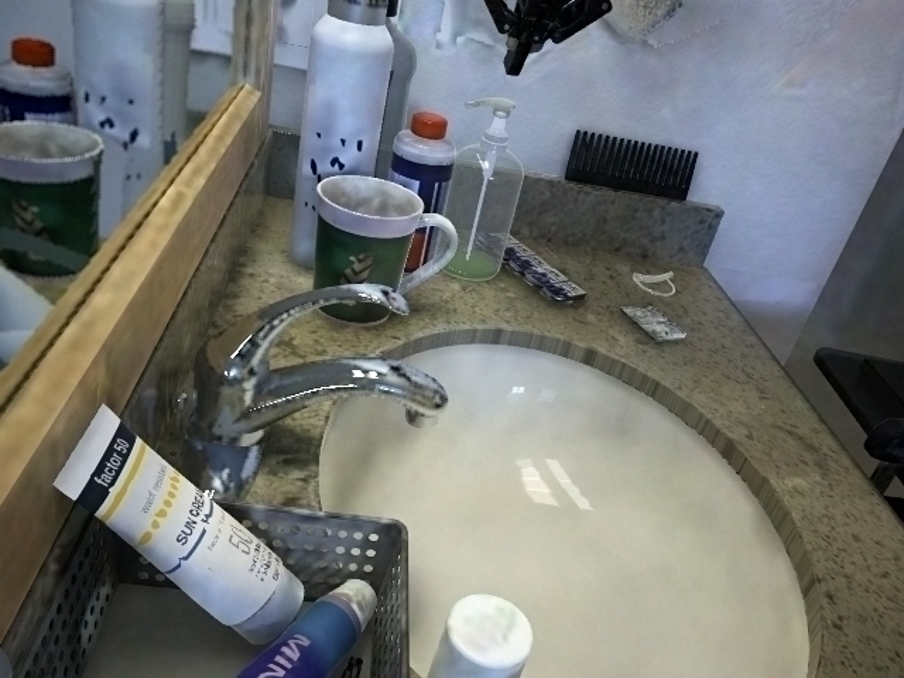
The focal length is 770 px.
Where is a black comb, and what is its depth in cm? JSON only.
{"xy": [643, 185], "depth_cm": 91.4}
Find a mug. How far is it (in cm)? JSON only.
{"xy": [366, 230], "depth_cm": 62.0}
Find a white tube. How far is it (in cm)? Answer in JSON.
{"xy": [123, 486], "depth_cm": 33.6}
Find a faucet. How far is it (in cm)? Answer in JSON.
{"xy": [228, 461], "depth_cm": 47.7}
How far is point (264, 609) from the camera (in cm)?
36.8
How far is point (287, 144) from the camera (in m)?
0.859
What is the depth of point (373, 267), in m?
0.641
